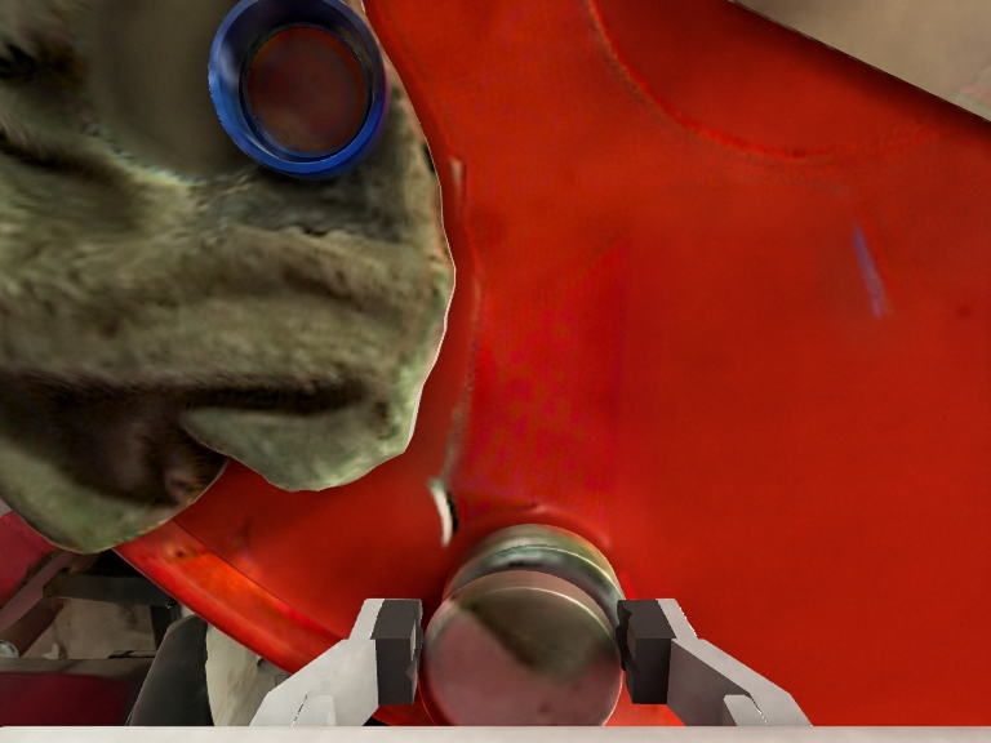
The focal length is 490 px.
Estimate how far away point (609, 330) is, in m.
0.14
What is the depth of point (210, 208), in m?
0.12
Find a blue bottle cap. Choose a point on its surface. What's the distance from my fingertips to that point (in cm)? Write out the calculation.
Where the fingertips would meet: at (519, 618), depth ≈ 13.3 cm
Blue bottle cap: at (309, 74), depth ≈ 12.0 cm
Ahead = object depth − fingertip depth = 12.0 − 13.3 = -1.3 cm
Right of the fingertips ≈ -5.2 cm
Down from the fingertips ≈ -14.0 cm
Total distance = √(ahead² + right² + down²) = √((-1.3)² + (-5.2)² + (-14.0)²) = 15.0 cm
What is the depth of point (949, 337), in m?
0.14
